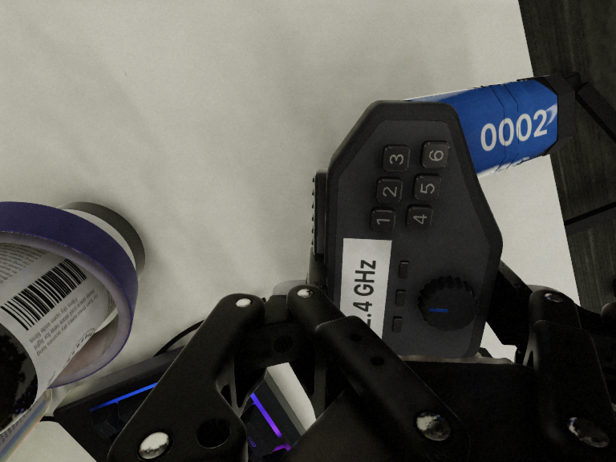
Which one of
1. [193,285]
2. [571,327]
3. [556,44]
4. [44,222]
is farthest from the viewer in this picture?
[556,44]

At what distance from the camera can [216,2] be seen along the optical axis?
0.527ft

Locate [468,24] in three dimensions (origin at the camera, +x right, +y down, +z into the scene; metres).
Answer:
(0.072, -0.093, 0.163)

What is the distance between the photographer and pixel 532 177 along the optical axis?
190mm

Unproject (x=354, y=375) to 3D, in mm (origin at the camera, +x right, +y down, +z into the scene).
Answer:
(10, 31, 76)

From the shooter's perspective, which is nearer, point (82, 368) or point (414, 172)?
point (414, 172)

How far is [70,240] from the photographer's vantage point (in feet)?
0.46

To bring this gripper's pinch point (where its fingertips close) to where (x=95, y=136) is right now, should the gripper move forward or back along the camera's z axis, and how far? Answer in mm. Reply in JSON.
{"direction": "forward", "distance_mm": 20}

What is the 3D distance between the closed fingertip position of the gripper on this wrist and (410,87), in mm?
83

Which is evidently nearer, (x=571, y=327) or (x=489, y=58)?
(x=571, y=327)

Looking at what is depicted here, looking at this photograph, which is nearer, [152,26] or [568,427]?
[568,427]

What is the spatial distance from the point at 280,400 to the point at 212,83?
0.19 m

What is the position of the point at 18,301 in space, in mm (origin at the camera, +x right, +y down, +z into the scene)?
(-99, 24, 124)

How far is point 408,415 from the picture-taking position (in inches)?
2.56

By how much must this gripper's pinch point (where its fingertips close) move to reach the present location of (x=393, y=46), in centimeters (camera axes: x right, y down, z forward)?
(0.1, -9.8, 0.4)

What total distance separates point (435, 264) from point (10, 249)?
0.528ft

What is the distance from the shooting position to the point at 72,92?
0.17 metres

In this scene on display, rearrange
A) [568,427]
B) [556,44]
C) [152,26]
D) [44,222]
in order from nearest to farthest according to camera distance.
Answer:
[568,427] < [44,222] < [152,26] < [556,44]

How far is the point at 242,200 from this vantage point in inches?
7.70

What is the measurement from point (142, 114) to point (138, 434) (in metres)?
0.16

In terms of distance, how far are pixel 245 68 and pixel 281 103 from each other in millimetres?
23

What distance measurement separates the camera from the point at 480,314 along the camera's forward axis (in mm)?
136

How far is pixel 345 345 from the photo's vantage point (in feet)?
0.27

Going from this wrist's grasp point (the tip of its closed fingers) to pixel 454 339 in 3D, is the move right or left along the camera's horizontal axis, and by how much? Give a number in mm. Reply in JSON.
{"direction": "right", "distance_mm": 18}

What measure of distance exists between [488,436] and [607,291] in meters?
1.32

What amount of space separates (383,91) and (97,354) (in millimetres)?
184

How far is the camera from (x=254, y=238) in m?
0.20
